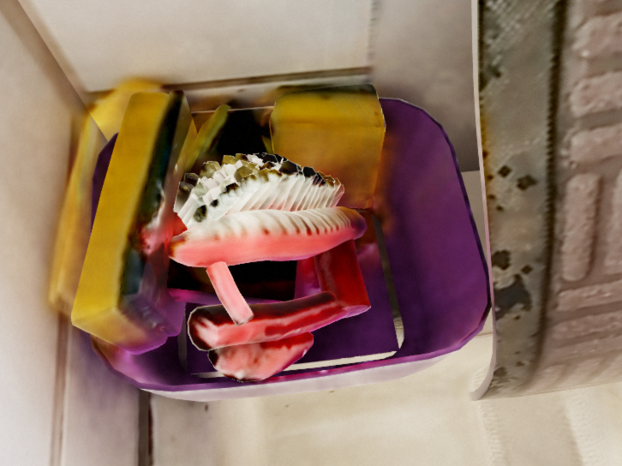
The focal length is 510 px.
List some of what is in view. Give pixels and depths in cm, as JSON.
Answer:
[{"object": "red scrub brush", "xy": [287, 207], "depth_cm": 20.7}]

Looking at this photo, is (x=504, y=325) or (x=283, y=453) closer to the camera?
(x=504, y=325)

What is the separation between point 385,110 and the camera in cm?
25.2

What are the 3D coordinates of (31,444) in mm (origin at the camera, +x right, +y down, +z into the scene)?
(-89, 67, 161)

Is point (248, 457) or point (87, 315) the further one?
point (248, 457)

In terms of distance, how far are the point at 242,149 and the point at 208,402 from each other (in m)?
0.14

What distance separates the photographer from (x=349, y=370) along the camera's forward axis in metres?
0.20

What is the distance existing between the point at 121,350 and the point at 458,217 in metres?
0.16

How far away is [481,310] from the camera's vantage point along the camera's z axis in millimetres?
213

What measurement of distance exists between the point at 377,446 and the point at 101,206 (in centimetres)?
44.8

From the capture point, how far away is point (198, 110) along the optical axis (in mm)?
250

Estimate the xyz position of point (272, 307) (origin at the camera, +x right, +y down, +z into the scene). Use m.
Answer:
(-0.015, 0.029, 0.196)

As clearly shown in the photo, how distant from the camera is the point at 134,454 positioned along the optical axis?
0.843 ft

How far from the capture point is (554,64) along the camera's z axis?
148 millimetres

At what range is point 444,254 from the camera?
25.5 centimetres

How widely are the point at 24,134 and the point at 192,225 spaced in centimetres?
6.9

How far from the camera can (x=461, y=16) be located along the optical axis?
0.21 meters

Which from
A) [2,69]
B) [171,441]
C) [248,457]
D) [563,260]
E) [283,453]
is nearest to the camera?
[2,69]
